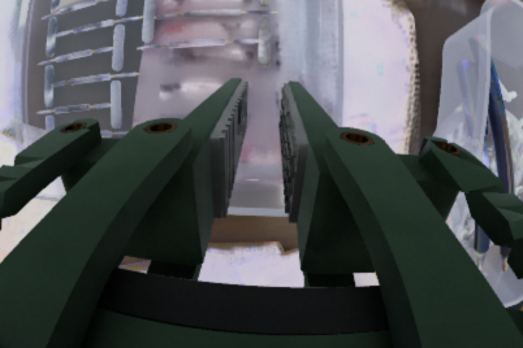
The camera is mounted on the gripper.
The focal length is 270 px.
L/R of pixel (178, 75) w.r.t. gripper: left
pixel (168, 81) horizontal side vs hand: left
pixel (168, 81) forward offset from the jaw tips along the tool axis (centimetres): 3.8
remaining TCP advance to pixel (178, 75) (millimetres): 39
